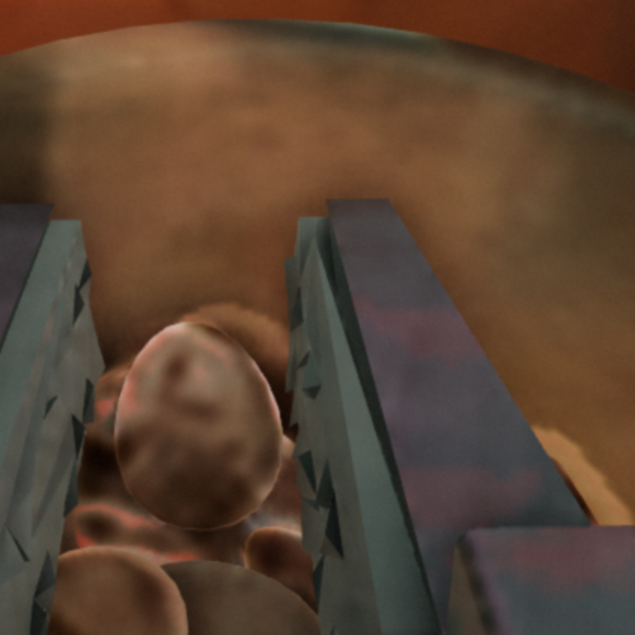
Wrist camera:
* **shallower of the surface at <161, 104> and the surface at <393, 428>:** surface at <393, 428>
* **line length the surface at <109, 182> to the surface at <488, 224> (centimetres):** 3.2
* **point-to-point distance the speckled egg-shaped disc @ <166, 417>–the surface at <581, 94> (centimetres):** 4.1
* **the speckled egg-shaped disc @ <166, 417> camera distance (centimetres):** 8.1
